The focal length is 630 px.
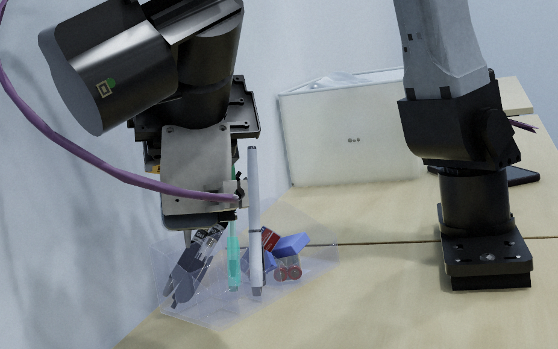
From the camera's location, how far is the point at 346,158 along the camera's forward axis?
97.9cm

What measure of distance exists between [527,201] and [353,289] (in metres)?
0.31

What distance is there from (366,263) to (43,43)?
1.294 ft

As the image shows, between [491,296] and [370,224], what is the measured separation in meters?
0.25

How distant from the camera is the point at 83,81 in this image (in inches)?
13.85

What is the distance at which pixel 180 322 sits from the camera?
0.56 metres

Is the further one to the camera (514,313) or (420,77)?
(420,77)

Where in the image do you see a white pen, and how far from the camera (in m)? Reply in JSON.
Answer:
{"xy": [254, 219], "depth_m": 0.586}

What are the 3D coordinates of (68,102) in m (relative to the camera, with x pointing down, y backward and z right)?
(-0.046, -0.393, -0.134)

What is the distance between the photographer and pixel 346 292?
575mm

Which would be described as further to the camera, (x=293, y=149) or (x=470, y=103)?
(x=293, y=149)

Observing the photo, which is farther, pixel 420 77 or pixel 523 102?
pixel 523 102

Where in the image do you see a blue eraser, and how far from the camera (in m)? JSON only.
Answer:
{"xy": [290, 244], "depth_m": 0.616}

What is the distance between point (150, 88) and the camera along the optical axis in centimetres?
37.9

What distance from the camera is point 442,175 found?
1.982 ft

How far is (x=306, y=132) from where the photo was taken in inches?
38.92

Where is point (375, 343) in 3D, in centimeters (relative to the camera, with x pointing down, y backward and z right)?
(12.6, -47.5, 7.2)

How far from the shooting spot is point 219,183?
44.3 cm

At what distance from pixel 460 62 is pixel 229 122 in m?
0.21
